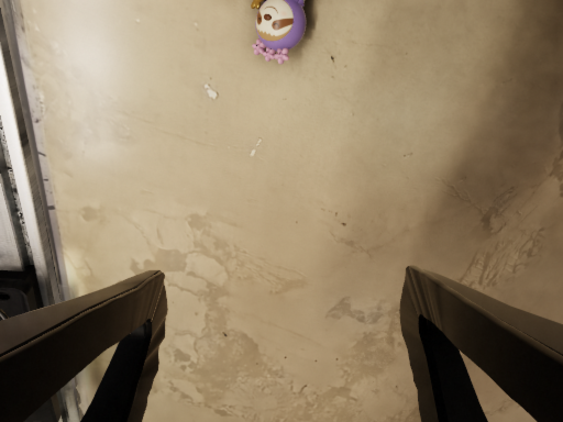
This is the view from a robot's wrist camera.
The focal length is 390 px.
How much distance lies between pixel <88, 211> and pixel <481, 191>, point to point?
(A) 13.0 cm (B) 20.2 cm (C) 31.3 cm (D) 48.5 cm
C
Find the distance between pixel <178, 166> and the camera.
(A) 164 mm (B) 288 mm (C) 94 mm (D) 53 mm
B
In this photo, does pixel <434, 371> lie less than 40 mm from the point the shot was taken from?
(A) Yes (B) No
B
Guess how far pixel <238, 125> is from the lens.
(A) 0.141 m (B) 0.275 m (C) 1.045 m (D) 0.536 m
B
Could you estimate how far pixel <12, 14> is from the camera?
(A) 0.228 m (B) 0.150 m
A
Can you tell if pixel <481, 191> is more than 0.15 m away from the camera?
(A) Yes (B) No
A
